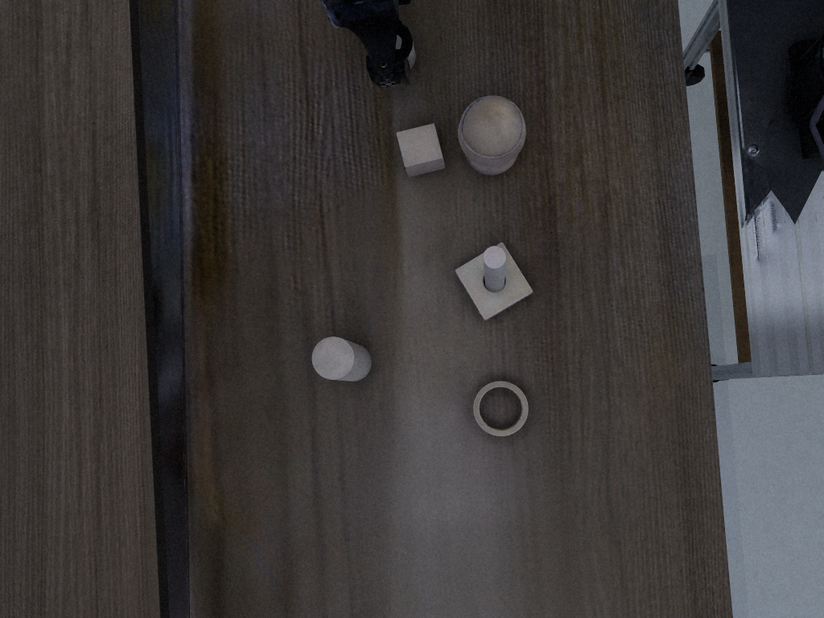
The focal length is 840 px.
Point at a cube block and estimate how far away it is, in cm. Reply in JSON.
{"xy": [422, 158], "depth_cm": 63.8}
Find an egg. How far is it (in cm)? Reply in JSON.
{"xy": [484, 122], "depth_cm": 58.9}
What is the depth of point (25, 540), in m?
0.529
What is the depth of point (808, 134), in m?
0.619
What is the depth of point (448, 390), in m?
0.649
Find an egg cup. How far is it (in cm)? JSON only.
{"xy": [489, 168], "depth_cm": 65.7}
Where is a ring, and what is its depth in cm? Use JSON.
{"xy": [504, 433], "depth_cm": 62.7}
